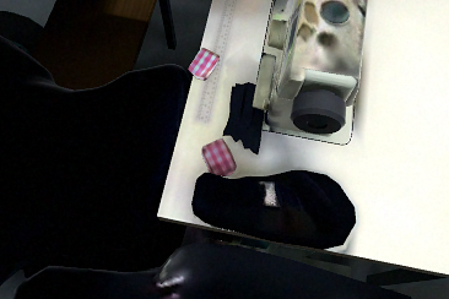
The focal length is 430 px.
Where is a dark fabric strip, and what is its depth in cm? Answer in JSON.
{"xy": [238, 98], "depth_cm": 78.2}
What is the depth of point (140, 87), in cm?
82.7
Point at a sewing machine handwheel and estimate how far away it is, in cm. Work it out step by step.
Position in the image: (310, 118)
Endpoints: (290, 112), (345, 112)
Apparent span = 345 − 290 = 55 px
Actual span ≈ 7.1 cm
Distance from the camera = focal length × actual span / apparent span = 430 × 7.1 / 55 = 55.5 cm
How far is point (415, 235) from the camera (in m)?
0.70
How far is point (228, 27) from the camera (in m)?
0.85
